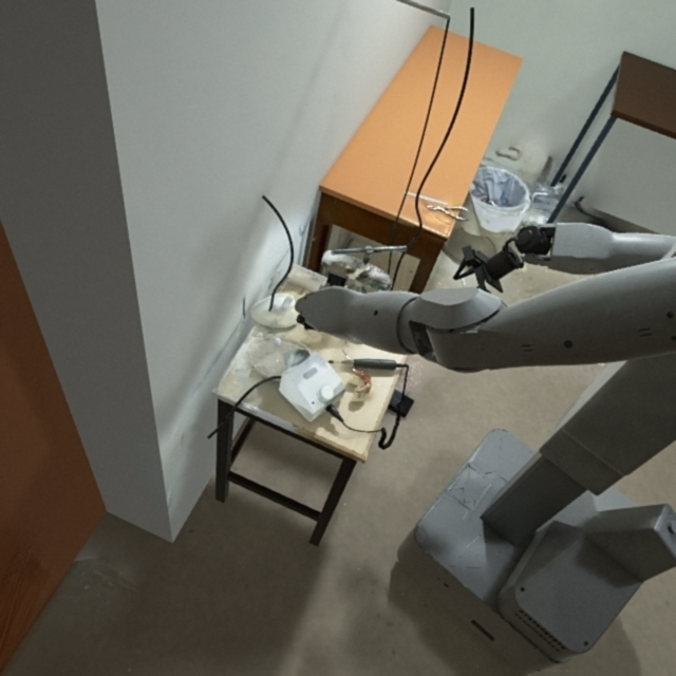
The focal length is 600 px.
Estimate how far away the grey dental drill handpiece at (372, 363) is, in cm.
150.9
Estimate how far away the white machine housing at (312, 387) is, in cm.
135.4
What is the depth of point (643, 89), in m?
2.365
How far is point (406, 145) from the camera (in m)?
1.853
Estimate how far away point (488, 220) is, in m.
2.445
